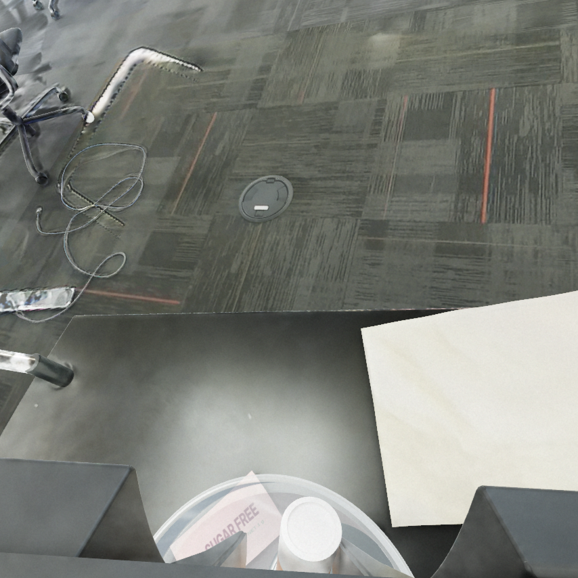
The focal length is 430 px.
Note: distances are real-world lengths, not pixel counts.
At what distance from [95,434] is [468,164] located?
1513 mm

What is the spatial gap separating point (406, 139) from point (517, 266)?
660mm

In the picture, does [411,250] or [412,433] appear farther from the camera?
[411,250]

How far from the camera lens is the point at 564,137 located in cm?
142.1

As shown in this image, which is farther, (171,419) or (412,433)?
(171,419)

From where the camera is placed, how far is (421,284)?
133.8cm

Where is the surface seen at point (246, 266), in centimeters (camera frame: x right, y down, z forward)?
(-15.9, -8.4, 158.4)

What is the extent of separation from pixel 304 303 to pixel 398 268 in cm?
32.8

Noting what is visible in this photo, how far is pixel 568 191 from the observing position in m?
1.33

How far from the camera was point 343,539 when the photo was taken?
134 millimetres

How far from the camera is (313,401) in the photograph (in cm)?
25.7

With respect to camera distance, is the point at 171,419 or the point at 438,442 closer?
the point at 438,442

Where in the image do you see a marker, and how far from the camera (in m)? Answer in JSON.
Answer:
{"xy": [310, 543], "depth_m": 0.124}

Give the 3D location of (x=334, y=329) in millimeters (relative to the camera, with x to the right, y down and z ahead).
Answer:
(29, 26, 273)

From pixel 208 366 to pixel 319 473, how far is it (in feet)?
0.33

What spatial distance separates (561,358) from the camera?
224 mm

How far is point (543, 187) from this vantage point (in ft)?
4.46

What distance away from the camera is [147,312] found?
1.63 m
